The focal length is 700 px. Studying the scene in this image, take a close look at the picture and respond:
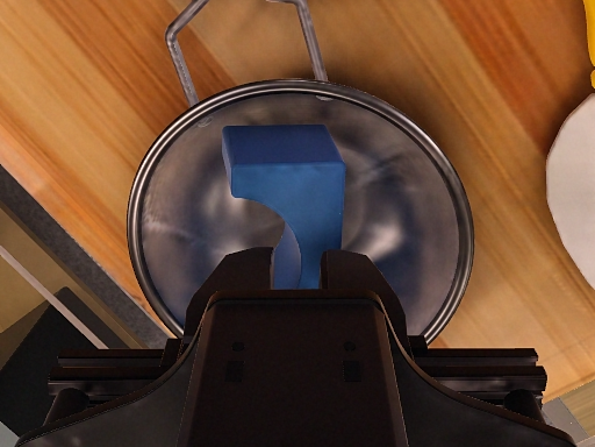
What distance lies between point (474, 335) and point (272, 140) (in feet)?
0.34

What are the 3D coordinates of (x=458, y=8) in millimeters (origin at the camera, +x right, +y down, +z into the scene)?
(44, -59, 192)

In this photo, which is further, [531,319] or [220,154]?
[531,319]

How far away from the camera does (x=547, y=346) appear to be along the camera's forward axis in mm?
237

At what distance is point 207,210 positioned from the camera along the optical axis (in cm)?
22.0

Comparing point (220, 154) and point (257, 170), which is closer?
point (257, 170)

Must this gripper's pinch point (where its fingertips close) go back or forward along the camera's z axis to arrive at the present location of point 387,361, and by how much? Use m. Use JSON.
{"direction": "back", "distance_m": 0.085}

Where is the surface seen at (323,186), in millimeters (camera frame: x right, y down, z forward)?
(7, -9, 179)

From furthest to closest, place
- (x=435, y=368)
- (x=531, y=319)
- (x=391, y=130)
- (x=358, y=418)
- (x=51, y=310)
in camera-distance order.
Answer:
1. (x=51, y=310)
2. (x=531, y=319)
3. (x=391, y=130)
4. (x=435, y=368)
5. (x=358, y=418)

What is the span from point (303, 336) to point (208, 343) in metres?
0.01

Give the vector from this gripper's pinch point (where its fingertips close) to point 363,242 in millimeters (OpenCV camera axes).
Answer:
(22, -9, 40)

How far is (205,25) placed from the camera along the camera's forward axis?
20.0 cm

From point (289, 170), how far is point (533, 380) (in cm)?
7.5

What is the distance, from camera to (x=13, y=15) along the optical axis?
0.671ft

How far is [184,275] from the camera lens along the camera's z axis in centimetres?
21.9

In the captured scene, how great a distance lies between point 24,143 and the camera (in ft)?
0.73

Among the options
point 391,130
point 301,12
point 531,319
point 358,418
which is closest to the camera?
point 358,418

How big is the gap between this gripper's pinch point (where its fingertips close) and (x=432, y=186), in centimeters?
4.8

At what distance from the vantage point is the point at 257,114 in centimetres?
20.0

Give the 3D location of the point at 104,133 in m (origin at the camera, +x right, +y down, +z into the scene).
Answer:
(-0.060, -0.028, 0.218)

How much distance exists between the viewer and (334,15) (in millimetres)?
196

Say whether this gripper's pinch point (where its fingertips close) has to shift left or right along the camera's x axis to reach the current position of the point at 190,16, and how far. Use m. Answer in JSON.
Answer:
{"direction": "left", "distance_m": 0.026}

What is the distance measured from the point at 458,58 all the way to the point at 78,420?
13.9cm

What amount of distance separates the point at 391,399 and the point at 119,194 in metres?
0.16

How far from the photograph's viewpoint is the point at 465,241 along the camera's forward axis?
0.622ft

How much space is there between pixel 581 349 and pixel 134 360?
0.524 feet

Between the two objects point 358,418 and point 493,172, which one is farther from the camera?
point 493,172
